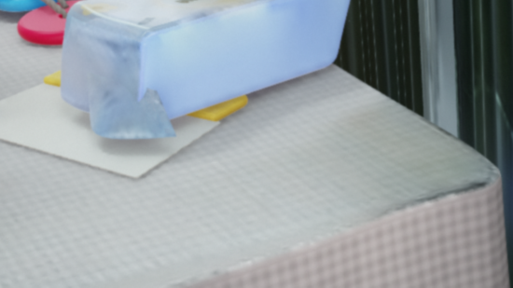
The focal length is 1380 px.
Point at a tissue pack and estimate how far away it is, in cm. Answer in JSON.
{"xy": [211, 14], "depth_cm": 104.7}
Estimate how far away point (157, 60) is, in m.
1.01
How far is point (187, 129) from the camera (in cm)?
104.3
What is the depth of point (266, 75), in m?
1.08
